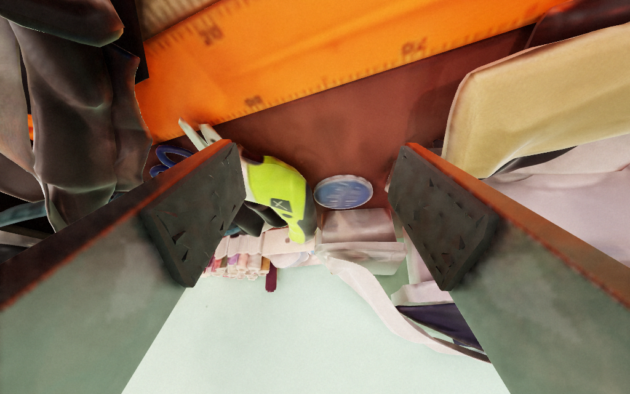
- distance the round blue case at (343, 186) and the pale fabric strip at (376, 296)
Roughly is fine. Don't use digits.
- five inches
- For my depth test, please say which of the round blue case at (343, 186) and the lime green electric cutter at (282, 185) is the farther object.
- the round blue case
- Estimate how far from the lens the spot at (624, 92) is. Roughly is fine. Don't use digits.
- three inches
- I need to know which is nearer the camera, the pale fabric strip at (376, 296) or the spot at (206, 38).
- the spot at (206, 38)
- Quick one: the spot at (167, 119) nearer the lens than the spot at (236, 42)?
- no
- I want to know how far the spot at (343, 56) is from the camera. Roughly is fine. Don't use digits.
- four inches
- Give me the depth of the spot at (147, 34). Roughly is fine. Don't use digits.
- four inches
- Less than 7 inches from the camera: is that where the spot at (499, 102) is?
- yes
